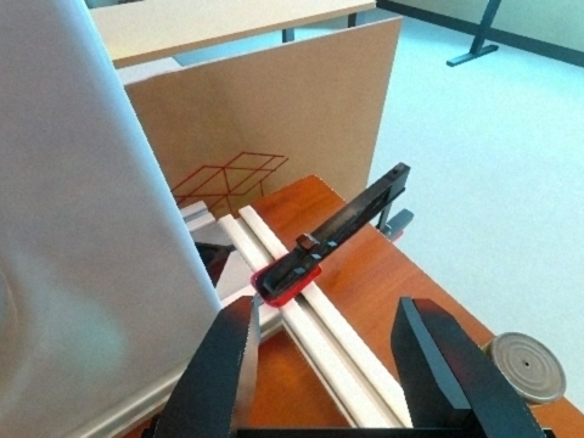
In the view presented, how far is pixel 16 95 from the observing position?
75 millimetres

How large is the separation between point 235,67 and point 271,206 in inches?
6.38

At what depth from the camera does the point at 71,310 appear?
0.13m

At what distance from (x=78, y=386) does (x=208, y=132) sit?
0.25 m

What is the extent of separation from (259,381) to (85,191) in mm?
207

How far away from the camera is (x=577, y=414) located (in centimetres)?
21.7

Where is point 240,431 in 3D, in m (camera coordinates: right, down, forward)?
(-0.012, 0.051, 0.069)

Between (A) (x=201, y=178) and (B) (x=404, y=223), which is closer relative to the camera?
(A) (x=201, y=178)

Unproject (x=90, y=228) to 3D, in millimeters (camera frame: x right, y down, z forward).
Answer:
(-75, 3, 109)

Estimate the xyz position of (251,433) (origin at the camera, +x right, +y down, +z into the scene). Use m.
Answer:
(-0.010, 0.051, 0.069)

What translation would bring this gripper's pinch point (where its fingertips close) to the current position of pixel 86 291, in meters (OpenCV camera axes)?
(-0.101, -0.004, 0.022)

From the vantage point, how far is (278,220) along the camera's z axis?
14.07 inches

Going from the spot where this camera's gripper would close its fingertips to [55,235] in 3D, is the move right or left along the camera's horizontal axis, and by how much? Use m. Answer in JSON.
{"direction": "left", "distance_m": 0.096}

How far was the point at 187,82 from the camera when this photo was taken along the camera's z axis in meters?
0.28

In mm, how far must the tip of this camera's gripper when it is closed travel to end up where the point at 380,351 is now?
182

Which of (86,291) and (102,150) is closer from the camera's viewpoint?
(102,150)

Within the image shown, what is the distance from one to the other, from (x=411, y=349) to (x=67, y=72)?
124 millimetres

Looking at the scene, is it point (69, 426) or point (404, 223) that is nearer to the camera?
point (69, 426)

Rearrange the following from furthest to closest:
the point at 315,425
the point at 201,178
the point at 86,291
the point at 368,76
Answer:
the point at 368,76, the point at 201,178, the point at 315,425, the point at 86,291

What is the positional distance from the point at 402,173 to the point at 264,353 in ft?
0.72

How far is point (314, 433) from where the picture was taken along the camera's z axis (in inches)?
2.71

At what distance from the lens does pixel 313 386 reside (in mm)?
237

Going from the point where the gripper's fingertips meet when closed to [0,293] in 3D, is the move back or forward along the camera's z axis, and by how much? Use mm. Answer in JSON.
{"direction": "forward", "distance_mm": 30}

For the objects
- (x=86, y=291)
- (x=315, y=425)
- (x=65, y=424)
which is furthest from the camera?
(x=315, y=425)

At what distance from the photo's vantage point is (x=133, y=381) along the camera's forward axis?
0.19 metres

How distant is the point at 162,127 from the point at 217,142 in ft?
0.21

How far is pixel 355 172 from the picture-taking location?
54.4 cm
